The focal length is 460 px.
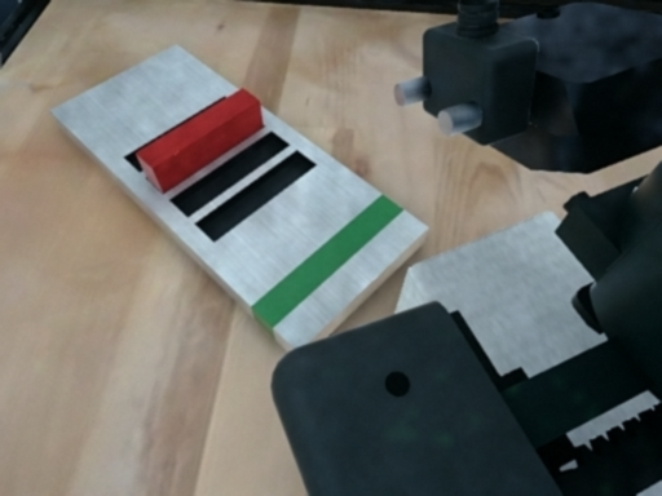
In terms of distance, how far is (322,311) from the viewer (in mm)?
196

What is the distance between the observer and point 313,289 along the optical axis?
20.2cm

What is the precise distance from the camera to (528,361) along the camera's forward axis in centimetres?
14.4

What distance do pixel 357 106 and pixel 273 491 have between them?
21.4cm

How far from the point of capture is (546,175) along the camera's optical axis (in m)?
0.26

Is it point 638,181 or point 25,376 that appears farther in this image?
point 25,376

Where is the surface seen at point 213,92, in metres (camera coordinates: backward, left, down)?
(-0.269, 0.068, -0.090)

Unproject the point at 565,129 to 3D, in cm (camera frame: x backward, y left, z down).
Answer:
(-9.1, -4.6, -2.3)

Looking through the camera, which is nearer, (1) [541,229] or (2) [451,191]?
(1) [541,229]

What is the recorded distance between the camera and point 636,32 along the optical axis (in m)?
0.10

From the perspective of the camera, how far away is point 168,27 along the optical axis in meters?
0.33

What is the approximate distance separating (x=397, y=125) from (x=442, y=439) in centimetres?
22.8

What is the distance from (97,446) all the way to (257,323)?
0.254 feet

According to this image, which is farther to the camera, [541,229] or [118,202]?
[118,202]

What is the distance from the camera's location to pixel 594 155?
96 millimetres

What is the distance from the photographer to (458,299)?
15.5 centimetres

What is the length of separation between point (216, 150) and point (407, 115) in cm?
11.8

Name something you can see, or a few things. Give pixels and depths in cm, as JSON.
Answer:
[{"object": "bar", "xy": [208, 131], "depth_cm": 22.7}, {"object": "slotted panel", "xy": [288, 231], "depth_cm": 21.8}]
